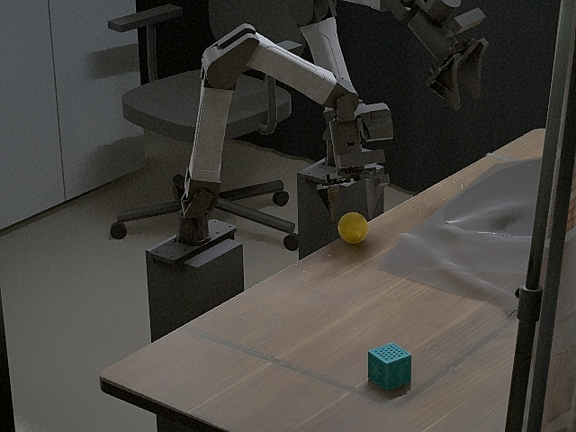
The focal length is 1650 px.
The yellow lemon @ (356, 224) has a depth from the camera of 3.31 m.
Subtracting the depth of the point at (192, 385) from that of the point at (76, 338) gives 2.01 m.
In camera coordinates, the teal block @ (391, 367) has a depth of 2.79 m.
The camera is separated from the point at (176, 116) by 5.16 m.
